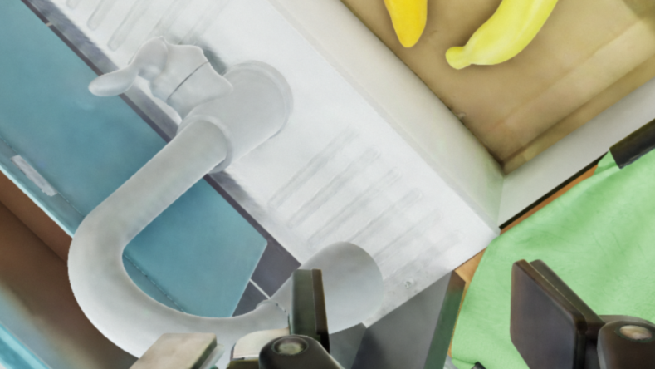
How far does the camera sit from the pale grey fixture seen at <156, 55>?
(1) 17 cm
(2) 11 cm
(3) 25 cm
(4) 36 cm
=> 4
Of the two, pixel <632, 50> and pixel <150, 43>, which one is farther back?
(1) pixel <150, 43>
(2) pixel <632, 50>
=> 2
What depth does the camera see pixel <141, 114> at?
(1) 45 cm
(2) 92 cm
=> 1
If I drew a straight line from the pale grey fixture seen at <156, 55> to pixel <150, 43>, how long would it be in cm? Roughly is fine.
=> 1 cm
